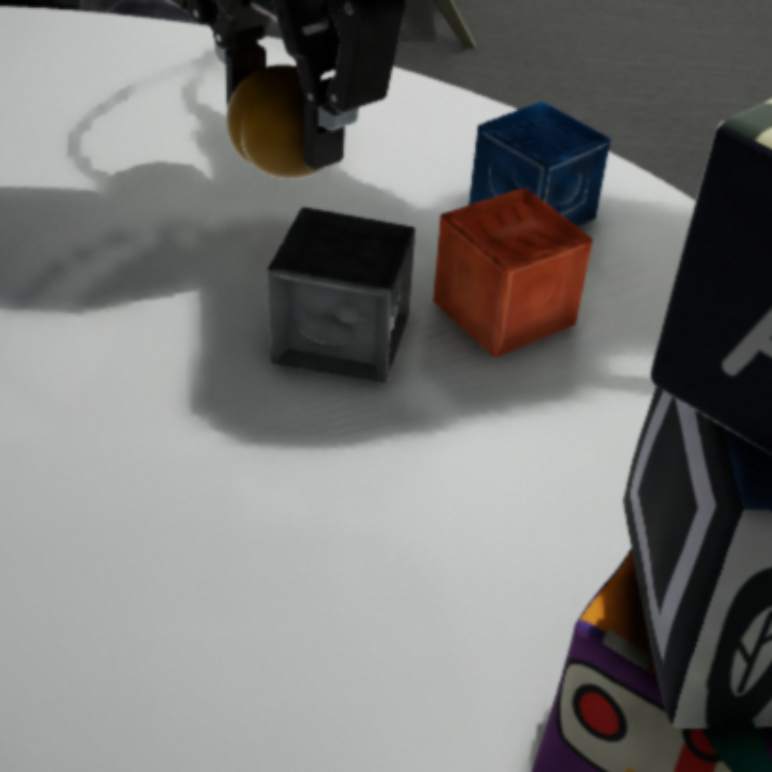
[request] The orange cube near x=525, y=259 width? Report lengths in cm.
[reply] 8.5
